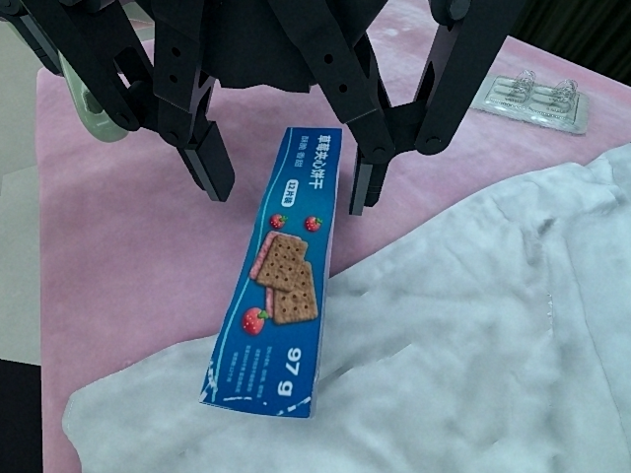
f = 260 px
Query: What is the distance between the camera and the blue box located at (x=280, y=275)? Reply in plain English.
Result: The scene depth at the blue box located at (x=280, y=275) is 153 mm.
Query: What is the distance between the camera and pixel (x=187, y=468)? Reply in plain English.
Result: The scene depth at pixel (x=187, y=468) is 139 mm.
Query: What is the distance between the camera and pixel (x=594, y=349)? Reply in plain English.
Result: The scene depth at pixel (x=594, y=349) is 161 mm.
